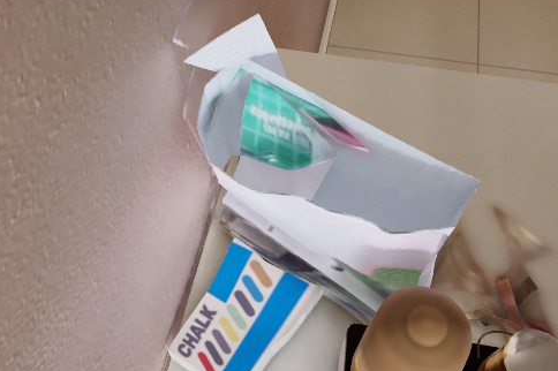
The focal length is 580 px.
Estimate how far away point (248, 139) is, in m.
0.45
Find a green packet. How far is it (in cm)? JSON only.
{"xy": [288, 138], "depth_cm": 44.5}
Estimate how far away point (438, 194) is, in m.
0.42
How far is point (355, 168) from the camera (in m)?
0.48
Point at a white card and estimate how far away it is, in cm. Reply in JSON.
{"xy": [247, 43], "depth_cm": 44.6}
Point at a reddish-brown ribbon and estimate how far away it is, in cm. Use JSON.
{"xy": [512, 324], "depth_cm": 52.5}
